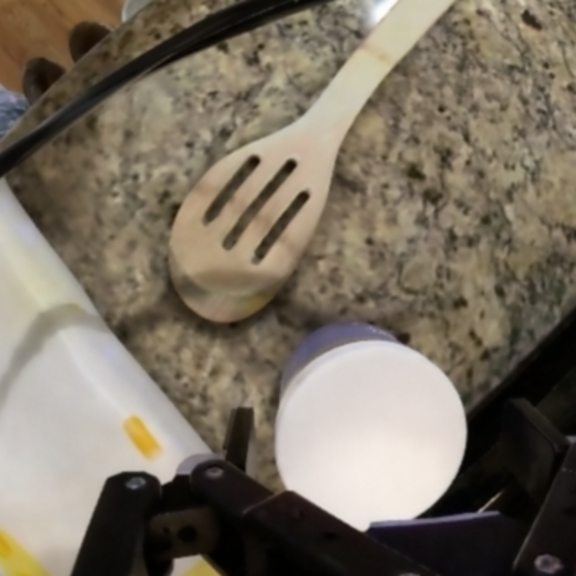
Compute the depth of the spot at (180,130) in camera coordinates. Answer in a sentence.
The range from the camera to the spot at (180,130) is 22.5 cm.
Which is more close to camera, the spot at (27,249) or the spot at (131,137)? Answer in a sentence.
For the spot at (27,249) versus the spot at (131,137), closer to the camera is the spot at (27,249).
Which is the far one, the slotted wooden spatula at (232,296) or the spot at (16,422)? Answer in a sentence.
Seen from the camera, of the slotted wooden spatula at (232,296) and the spot at (16,422) the further one is the slotted wooden spatula at (232,296).
